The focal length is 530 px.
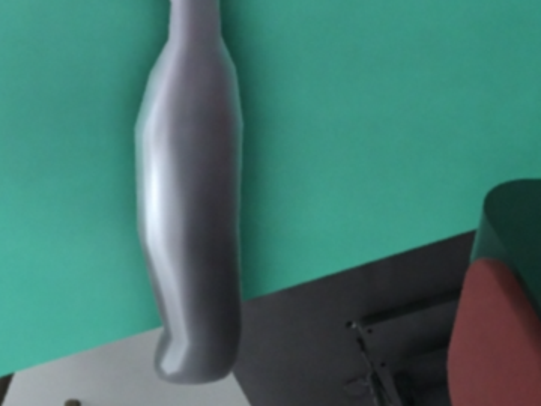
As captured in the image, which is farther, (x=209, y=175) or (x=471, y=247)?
(x=471, y=247)

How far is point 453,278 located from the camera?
2.231ft

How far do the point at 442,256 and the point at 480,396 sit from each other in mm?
587

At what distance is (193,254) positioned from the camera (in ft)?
0.41

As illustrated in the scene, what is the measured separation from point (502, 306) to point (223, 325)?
73 mm

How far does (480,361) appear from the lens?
0.09 metres

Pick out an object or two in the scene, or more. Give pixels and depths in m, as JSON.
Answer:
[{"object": "silver steel knife", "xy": [208, 259], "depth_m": 0.127}]

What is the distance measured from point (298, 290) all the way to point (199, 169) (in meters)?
0.56

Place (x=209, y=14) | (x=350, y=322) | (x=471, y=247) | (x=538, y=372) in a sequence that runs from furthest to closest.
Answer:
1. (x=350, y=322)
2. (x=471, y=247)
3. (x=209, y=14)
4. (x=538, y=372)

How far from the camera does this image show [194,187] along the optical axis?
0.380 feet

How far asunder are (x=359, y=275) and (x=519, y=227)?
1.901ft

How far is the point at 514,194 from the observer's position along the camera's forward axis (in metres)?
0.10

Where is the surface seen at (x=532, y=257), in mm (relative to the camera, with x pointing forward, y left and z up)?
(86, -37, -7)

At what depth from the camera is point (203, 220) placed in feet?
0.40

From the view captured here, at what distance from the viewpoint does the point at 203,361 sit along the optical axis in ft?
0.48

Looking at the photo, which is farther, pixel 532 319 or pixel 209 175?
pixel 209 175

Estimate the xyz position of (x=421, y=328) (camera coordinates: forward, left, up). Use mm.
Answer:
(698, -171, -140)

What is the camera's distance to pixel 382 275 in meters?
0.67
